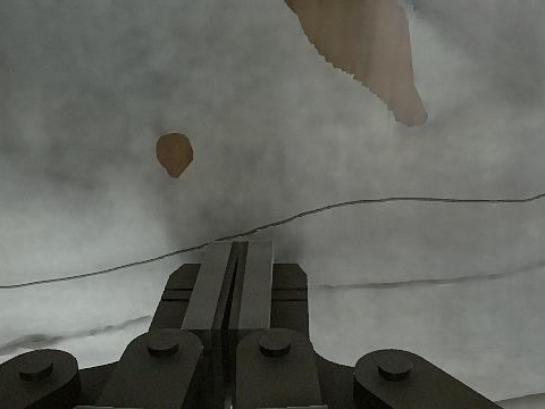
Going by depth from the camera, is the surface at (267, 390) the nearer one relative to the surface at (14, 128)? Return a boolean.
True
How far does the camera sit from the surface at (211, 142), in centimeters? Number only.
16
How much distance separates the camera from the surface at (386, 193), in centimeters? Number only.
15
